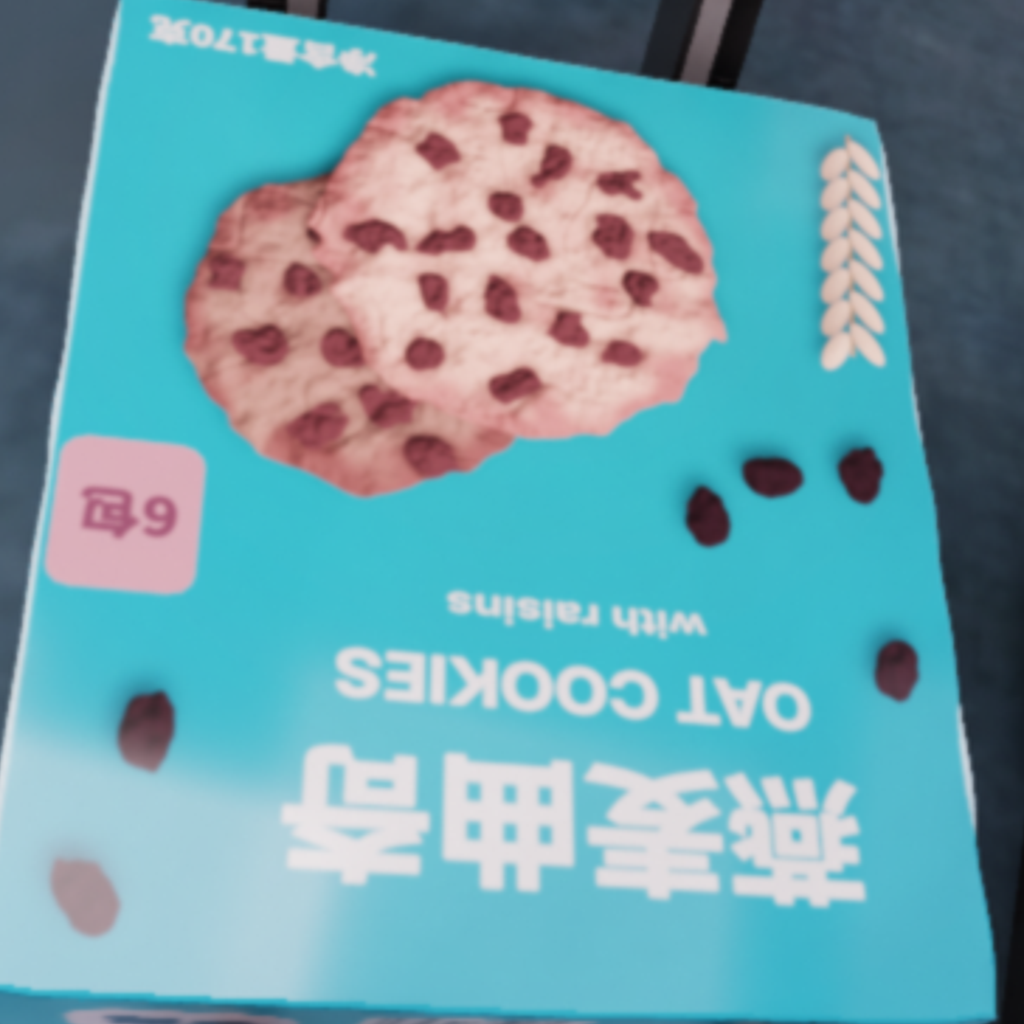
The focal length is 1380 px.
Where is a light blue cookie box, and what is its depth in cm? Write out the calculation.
Position in the image: (592, 760)
Edge pixels: (40, 512), (936, 539)
Size in pixels = √((936 - 40)² + (539 - 512)²) = 896 px
True size ≈ 13.2 cm
Distance from the camera = focal length × true size / size in pixels = 1380 × 13.2 / 896 = 20.3 cm
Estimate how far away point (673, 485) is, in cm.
20.7
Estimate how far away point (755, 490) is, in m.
0.21
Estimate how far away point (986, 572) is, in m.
0.28
